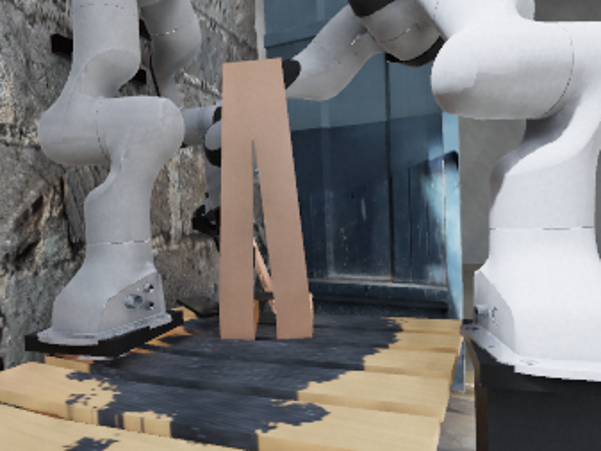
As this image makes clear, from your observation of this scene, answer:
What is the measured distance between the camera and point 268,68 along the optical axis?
76.8 centimetres

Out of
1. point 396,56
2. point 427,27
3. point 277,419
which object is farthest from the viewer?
point 396,56

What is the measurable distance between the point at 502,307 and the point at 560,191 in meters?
0.147

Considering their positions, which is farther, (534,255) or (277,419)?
(534,255)

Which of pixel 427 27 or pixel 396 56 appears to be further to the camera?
pixel 396 56

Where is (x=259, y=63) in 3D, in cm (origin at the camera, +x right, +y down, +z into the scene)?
(-7.2, -27.4, 76.8)

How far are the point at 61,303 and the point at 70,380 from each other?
13.0 cm

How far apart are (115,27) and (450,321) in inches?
31.01

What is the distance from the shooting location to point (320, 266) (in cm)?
161.1

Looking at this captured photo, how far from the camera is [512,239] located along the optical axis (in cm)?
57.8

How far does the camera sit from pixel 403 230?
1.493 meters

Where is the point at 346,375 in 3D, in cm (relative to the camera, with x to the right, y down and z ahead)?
(6.0, 19.9, 60.3)

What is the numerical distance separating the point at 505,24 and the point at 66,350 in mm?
719

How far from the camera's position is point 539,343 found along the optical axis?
0.496 meters

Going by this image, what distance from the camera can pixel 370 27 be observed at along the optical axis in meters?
0.826

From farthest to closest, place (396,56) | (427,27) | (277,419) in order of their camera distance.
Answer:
(396,56) → (427,27) → (277,419)

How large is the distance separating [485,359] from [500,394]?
84 mm

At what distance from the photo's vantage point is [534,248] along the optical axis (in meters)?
0.561

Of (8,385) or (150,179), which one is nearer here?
(8,385)

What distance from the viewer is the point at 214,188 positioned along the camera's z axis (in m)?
0.985

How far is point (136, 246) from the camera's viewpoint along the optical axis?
72.8cm

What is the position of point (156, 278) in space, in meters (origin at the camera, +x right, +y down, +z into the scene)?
(-0.250, 0.092, 0.749)

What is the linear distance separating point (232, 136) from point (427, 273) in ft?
3.009
